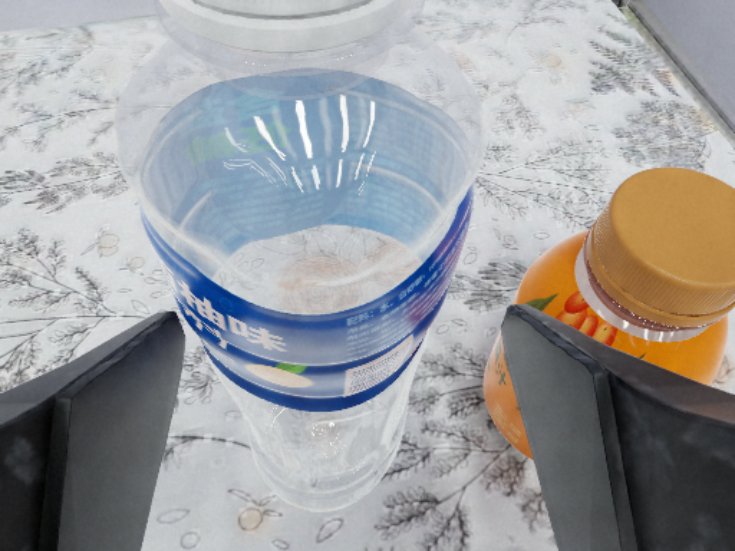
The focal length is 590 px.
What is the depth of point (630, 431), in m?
0.095
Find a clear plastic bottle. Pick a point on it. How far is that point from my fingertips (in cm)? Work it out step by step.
Where the fingertips would meet: at (339, 302), depth ≈ 14.7 cm
Clear plastic bottle: at (340, 204), depth ≈ 7.2 cm
Forward = object depth - fingertip depth = 7.2 - 14.7 = -7.5 cm
Right of the fingertips ≈ 0.4 cm
Down from the fingertips ≈ -1.6 cm
Total distance = √(forward² + right² + down²) = √((-7.5)² + 0.4² + (-1.6)²) = 7.7 cm
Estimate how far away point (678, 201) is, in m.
0.152
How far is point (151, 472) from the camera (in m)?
0.130
